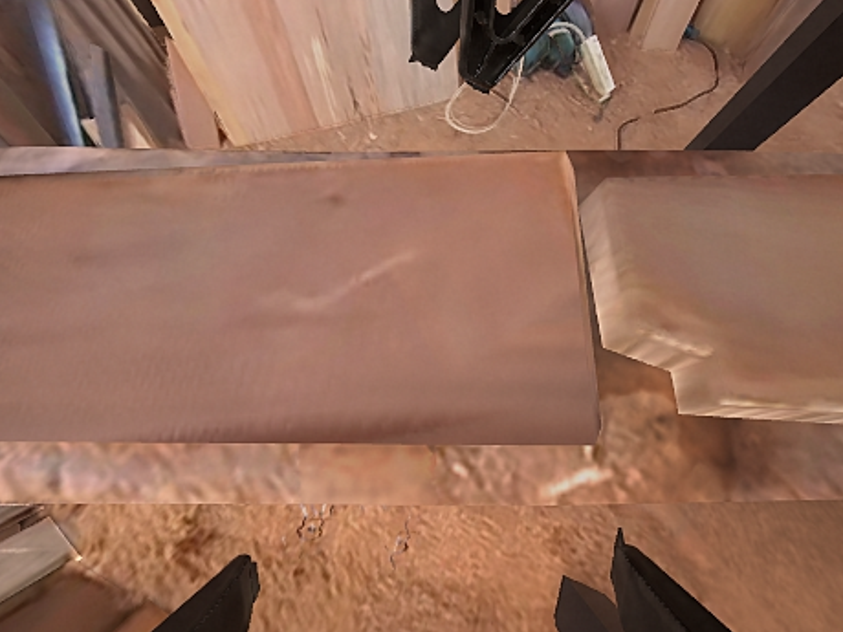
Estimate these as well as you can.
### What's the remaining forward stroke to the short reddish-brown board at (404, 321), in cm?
Around 7.4 centimeters to go.

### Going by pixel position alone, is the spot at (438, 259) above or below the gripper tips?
The spot at (438, 259) appears above the gripper tips in the photo.

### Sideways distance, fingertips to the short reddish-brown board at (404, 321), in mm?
From here, 15 millimeters to the left.

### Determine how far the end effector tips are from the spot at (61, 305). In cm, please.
18.5 centimeters from the fingertips.

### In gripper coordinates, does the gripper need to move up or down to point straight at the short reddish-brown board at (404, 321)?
Move up.

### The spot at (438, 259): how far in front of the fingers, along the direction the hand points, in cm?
That'd be 9.1 centimeters.

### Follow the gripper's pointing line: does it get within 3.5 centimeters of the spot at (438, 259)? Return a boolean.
false

